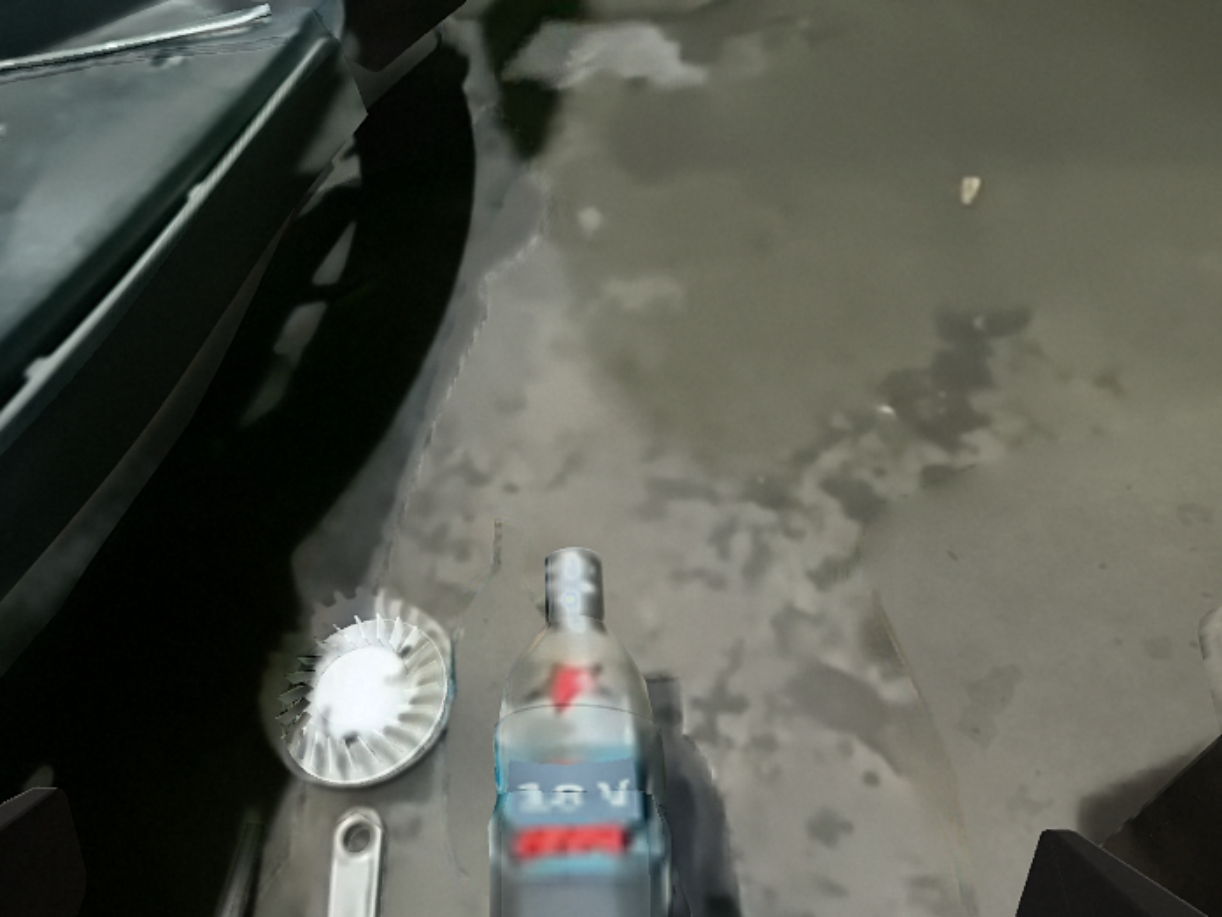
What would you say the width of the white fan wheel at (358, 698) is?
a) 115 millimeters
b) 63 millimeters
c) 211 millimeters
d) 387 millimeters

a

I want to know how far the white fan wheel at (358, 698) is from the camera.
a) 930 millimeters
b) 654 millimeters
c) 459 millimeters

b

